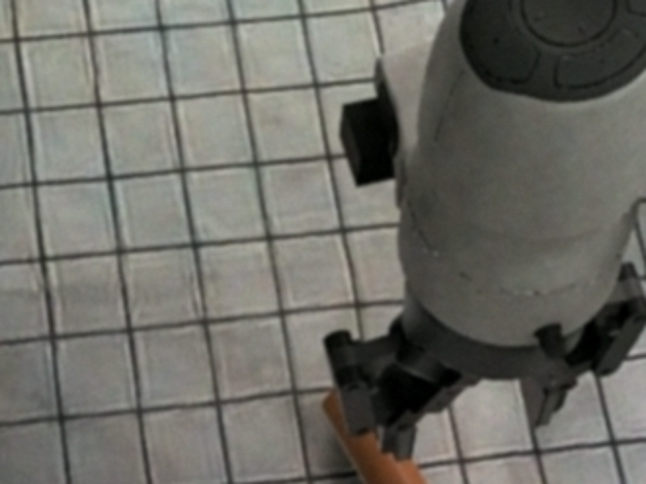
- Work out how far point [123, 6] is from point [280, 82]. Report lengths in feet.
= 0.3
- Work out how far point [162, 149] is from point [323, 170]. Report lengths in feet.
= 0.3
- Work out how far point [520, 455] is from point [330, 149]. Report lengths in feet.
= 0.7
